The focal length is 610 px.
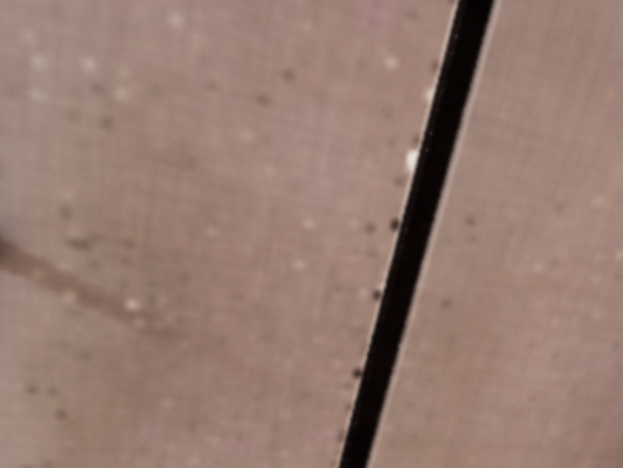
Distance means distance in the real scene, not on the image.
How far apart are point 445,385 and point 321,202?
7.1cm

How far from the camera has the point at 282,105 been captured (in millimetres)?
165

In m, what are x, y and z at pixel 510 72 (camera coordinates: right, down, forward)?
(0.054, -0.043, 0.165)

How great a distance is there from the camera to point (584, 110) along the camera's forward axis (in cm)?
16.9

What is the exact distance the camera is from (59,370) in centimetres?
18.0

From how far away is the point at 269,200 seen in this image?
0.171m

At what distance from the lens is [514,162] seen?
17.1 cm

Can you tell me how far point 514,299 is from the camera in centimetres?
18.3

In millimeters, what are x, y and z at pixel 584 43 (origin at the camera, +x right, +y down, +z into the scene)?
(75, -52, 164)

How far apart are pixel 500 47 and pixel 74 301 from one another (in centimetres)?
13.0

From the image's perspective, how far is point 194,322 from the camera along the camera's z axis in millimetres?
179

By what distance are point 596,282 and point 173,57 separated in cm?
13.5

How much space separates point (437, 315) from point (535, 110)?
0.066 m

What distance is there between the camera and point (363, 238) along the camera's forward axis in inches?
6.89

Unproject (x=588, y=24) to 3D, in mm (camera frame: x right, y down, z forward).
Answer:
(75, -57, 162)

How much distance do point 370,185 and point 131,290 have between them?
2.72 inches

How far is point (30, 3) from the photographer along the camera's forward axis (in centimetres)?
15.7

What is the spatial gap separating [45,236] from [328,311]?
0.073 m
